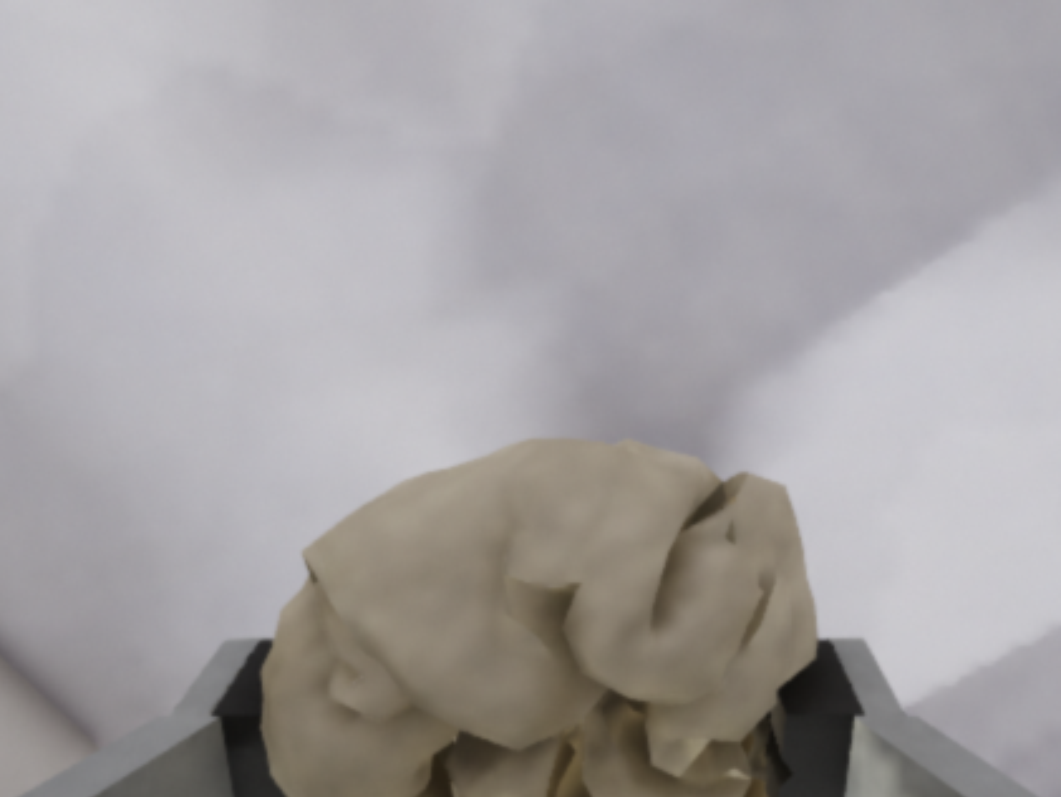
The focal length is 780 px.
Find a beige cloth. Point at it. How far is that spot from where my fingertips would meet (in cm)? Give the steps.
Where the fingertips would meet: pixel (547, 672), depth ≈ 11.3 cm
Beige cloth: pixel (487, 725), depth ≈ 8.1 cm
Ahead = object depth - fingertip depth = 8.1 - 11.3 = -3.2 cm
Right of the fingertips ≈ -0.4 cm
Down from the fingertips ≈ -0.7 cm
Total distance = √(ahead² + right² + down²) = √((-3.2)² + (-0.4)² + (-0.7)²) = 3.3 cm
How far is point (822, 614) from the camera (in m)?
0.18
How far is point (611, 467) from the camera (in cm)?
8.9
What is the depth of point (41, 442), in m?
0.17
